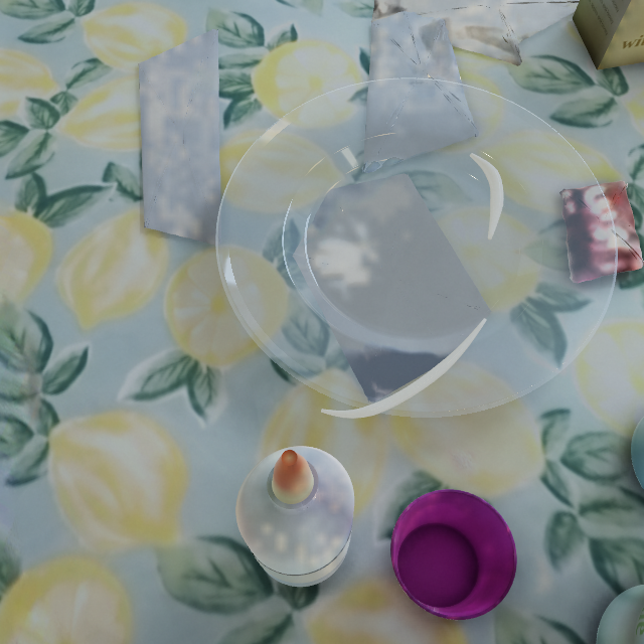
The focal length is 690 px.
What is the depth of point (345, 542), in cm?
30.1
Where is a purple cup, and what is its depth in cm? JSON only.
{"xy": [458, 545], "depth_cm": 34.9}
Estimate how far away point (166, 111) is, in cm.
47.6
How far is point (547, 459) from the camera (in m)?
0.370
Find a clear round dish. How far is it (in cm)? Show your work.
Pixel: (323, 253)
Opposite edges: (216, 249), (616, 245)
Span in the image = sqrt((616 - 216)**2 + (249 - 245)**2) = 400 px
Physical span ~ 23.4 cm
Depth = focal length * physical span / span in the image = 690 * 23.4 / 400 = 40.4 cm
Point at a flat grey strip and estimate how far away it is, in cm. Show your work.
Pixel: (180, 119)
Opposite edges: (141, 138), (219, 137)
Span in the image = sqrt((219 - 141)**2 + (138 - 137)**2) = 78 px
Physical span ~ 5.2 cm
Depth = focal length * physical span / span in the image = 690 * 5.2 / 78 = 46.0 cm
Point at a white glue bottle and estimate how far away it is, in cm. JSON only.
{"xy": [285, 489], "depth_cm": 23.8}
